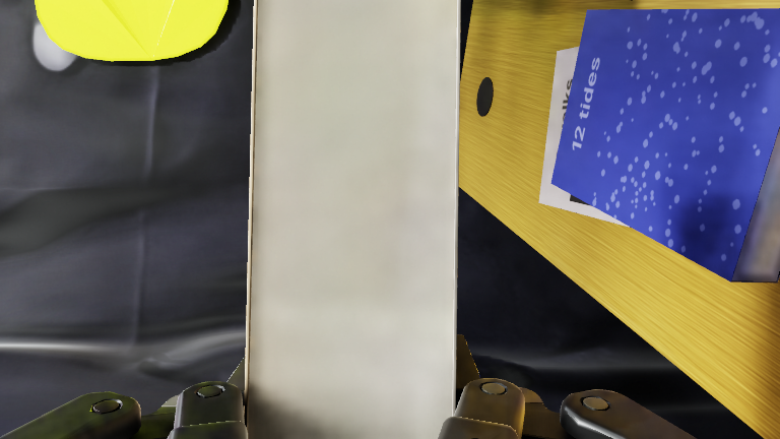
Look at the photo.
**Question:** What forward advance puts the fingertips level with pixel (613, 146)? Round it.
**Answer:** approximately 35 cm

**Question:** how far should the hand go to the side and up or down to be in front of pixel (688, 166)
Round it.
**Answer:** right: 22 cm; up: 4 cm

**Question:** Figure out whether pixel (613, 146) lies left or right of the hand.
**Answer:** right

